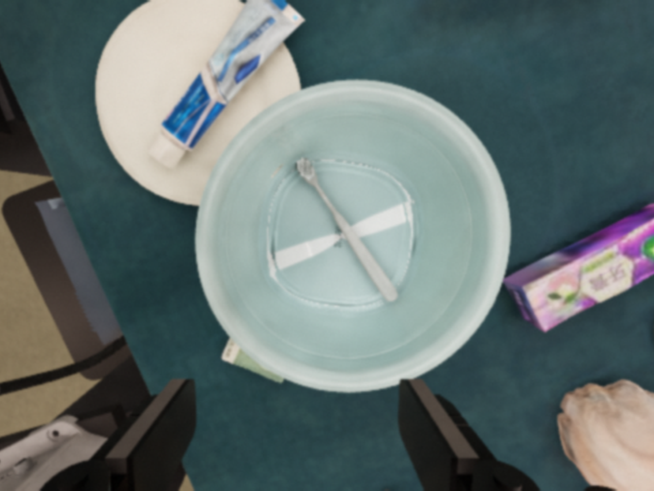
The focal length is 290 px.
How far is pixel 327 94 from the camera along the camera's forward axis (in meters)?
0.226

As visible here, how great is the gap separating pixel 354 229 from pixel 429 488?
0.260 m

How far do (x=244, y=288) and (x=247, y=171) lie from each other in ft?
0.358

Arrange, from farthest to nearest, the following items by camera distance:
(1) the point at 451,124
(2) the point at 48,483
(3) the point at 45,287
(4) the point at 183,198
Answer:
(3) the point at 45,287 → (4) the point at 183,198 → (1) the point at 451,124 → (2) the point at 48,483

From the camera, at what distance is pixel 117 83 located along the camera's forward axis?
284 mm

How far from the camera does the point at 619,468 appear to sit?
1.057ft

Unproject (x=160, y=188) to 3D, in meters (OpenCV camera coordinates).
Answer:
(-0.177, -0.060, 0.295)

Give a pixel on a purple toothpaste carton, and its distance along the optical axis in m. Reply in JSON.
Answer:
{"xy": [596, 281], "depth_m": 0.322}

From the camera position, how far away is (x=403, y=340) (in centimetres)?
28.6

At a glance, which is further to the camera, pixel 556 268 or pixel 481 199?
pixel 556 268

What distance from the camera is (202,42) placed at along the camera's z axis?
11.62 inches

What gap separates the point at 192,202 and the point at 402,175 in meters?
0.226

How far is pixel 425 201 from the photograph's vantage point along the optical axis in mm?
318

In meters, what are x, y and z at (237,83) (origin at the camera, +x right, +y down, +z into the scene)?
(-0.088, -0.157, 0.278)

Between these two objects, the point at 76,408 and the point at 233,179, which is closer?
the point at 233,179

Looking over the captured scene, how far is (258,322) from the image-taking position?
267 mm

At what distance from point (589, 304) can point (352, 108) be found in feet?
1.038

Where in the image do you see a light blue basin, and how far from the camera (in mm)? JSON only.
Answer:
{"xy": [316, 326], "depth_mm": 313}

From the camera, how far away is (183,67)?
29.9 cm
